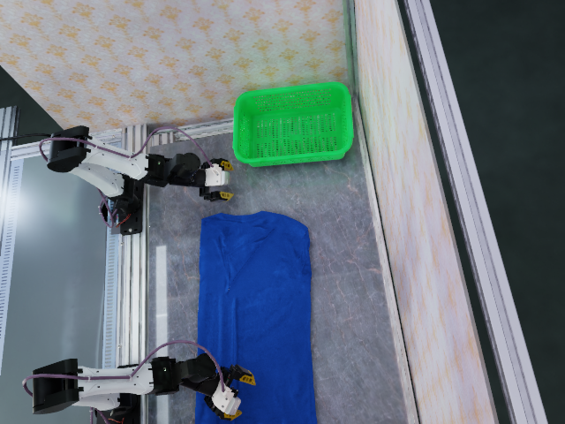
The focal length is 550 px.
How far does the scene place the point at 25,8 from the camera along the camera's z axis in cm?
142.1

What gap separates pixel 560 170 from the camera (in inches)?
95.95

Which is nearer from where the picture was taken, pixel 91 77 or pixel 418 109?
pixel 418 109

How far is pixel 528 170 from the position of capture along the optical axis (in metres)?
2.46

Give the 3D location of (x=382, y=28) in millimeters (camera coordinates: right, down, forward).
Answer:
(177, -324, 979)

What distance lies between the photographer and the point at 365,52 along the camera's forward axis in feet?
4.61

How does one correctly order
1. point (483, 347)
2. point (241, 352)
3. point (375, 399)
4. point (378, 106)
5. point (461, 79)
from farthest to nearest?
point (461, 79) > point (483, 347) > point (241, 352) > point (375, 399) > point (378, 106)

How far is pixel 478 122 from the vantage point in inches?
102.15

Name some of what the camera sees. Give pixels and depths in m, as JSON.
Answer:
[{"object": "green basket", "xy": [252, 153], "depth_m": 1.809}]

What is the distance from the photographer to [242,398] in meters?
1.50

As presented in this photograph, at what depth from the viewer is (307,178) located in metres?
1.74

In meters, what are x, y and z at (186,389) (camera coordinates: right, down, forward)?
(-0.267, 0.496, 1.543)

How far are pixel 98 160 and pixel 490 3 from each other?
2.29 m

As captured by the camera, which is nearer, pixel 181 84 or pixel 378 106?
pixel 378 106

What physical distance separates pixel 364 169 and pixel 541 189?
1112mm

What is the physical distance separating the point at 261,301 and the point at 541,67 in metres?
1.93

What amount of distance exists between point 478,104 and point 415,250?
1.84 metres

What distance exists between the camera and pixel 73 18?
147.0 cm
